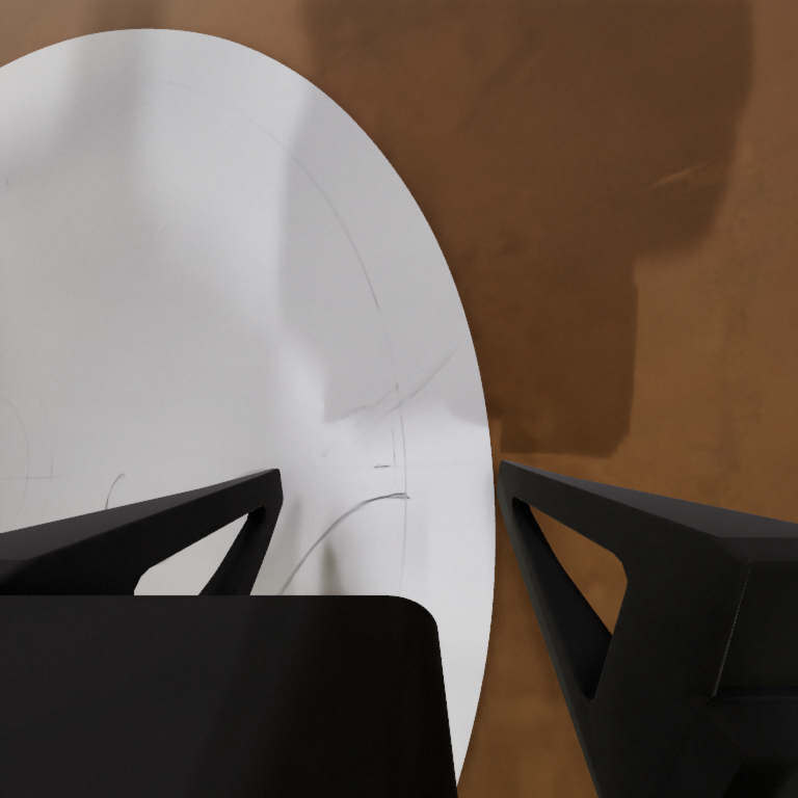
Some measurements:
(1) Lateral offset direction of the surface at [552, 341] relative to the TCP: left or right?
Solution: right
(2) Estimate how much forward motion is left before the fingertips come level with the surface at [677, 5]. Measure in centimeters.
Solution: 8.6 cm
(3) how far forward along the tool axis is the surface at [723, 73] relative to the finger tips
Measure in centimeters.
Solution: 6.6 cm
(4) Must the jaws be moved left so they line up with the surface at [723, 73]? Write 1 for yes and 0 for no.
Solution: 0
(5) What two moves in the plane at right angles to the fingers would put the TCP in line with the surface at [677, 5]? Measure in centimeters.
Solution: right by 12.9 cm, up by 19.1 cm
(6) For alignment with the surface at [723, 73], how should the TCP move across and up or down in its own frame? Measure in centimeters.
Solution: right by 14.1 cm, up by 15.6 cm
